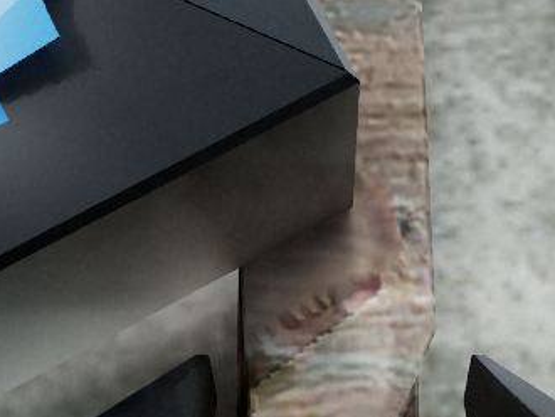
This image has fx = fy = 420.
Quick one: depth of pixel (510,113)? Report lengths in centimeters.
11.2

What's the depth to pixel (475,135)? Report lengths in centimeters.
11.3

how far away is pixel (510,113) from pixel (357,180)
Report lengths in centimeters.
6.0

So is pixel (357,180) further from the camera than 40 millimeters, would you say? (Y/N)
Y.

